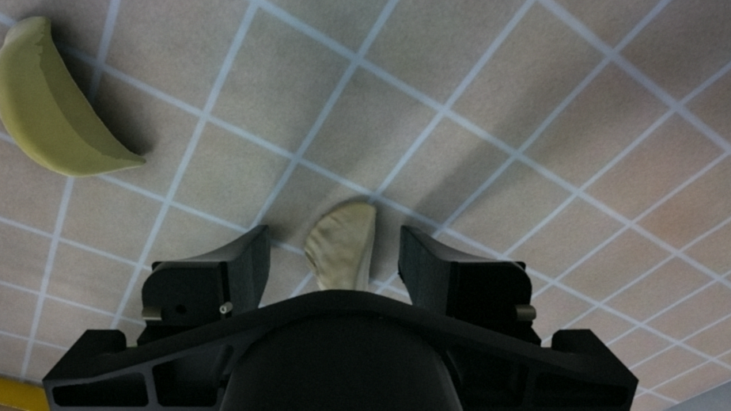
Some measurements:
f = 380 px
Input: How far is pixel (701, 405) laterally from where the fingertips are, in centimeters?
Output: 26.6 cm right.
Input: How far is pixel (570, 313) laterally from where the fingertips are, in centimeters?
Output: 13.6 cm right.
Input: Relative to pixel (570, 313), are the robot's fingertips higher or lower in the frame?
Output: Higher.
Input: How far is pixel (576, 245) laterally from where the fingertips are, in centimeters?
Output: 12.0 cm right.
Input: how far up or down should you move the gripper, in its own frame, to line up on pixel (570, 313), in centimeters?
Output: 5.5 cm down.
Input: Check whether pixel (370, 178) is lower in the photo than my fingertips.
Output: No.
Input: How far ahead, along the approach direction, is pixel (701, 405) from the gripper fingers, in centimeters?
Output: 5.1 cm.
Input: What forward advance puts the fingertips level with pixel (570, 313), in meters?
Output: 0.024 m.
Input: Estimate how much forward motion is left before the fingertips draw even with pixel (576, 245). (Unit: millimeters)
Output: 8 mm.
